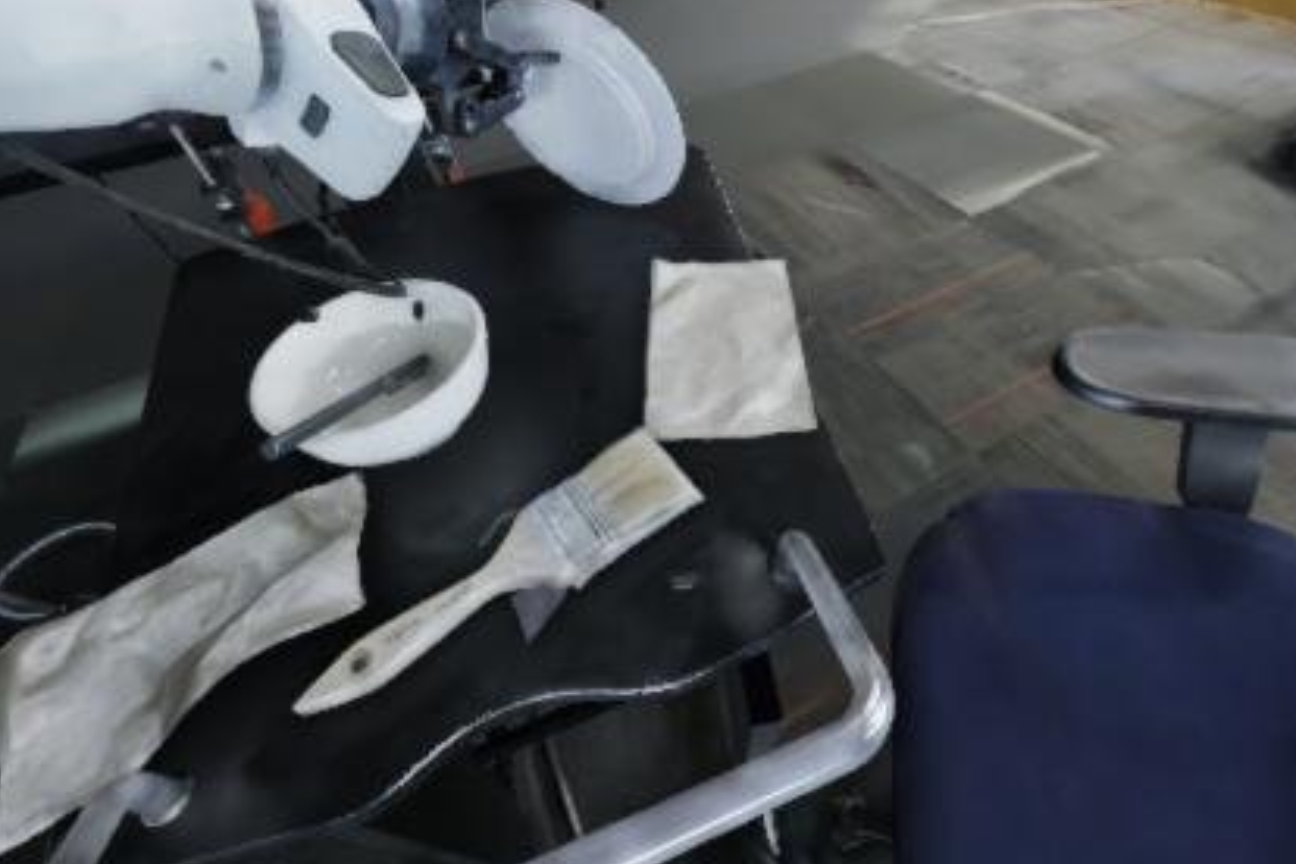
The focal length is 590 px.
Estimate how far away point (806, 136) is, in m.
2.138
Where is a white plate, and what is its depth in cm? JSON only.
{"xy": [602, 136], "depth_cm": 47.7}
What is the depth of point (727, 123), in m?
2.255
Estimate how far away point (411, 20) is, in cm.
28.9
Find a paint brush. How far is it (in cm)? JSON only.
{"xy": [530, 549], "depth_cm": 30.2}
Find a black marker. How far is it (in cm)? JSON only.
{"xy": [342, 408], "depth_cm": 31.5}
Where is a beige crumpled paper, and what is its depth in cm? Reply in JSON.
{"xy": [730, 361], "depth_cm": 39.8}
